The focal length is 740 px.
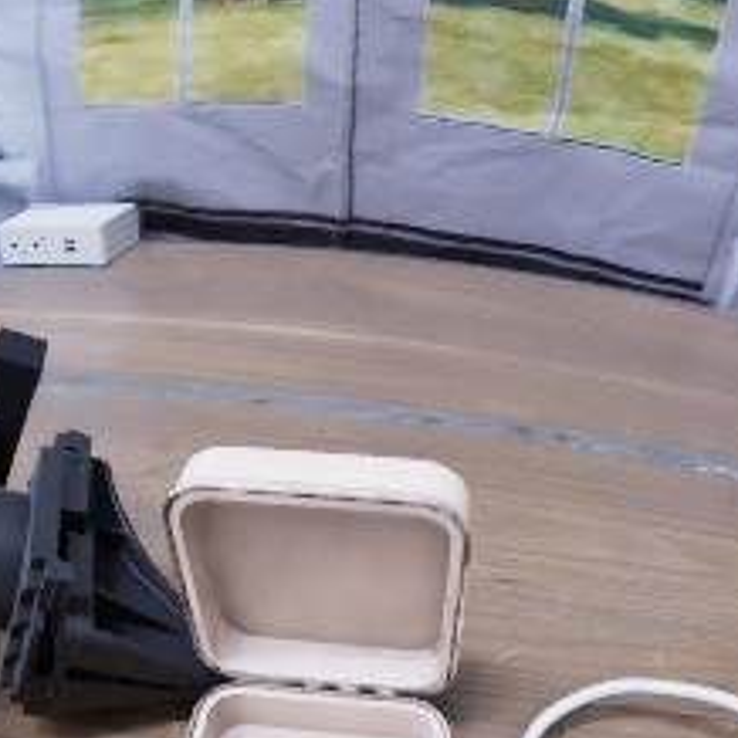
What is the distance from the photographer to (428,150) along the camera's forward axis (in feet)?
2.15

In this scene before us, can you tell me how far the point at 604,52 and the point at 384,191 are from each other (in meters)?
0.24

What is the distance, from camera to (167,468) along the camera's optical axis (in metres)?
0.43

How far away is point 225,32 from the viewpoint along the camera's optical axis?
0.63 metres

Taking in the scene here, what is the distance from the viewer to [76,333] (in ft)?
1.95

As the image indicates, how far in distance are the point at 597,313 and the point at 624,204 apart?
106mm

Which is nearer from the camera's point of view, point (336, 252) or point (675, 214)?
point (675, 214)

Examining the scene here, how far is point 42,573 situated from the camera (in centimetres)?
23.4

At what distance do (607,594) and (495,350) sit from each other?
251 millimetres

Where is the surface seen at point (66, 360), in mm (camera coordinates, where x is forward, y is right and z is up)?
(554, -236, 16)

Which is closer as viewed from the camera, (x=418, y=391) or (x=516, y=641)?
(x=516, y=641)

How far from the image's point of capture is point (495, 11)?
1.854 ft

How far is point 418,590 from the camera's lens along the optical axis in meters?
0.26

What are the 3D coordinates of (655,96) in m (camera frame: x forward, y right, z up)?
(0.573, 0.228, 0.241)

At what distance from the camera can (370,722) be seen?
0.26 metres

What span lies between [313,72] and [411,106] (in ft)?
0.30

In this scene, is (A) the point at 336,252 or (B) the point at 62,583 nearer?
(B) the point at 62,583
